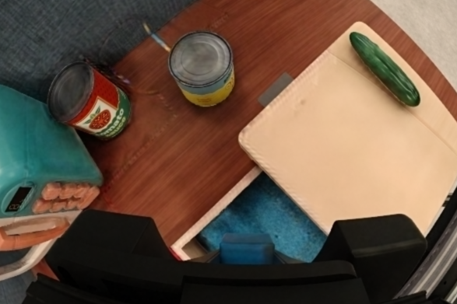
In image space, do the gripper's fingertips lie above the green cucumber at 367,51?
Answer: no
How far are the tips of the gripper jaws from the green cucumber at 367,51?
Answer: 16.3 cm
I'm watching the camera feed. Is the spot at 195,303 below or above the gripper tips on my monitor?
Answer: below
